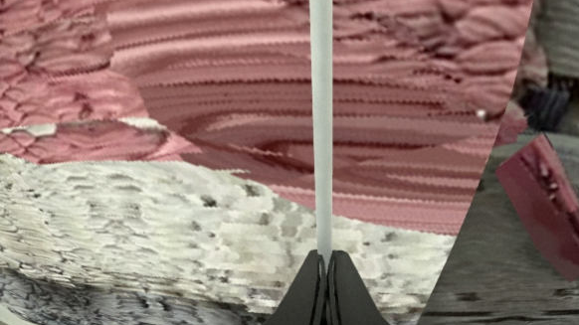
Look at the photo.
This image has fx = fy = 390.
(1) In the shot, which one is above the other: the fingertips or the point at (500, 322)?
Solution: the fingertips
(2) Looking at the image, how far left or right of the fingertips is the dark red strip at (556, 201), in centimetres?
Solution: right: 8.4
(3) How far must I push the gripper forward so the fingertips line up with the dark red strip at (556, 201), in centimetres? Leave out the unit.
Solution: 2.7
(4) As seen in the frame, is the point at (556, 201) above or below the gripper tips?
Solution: above
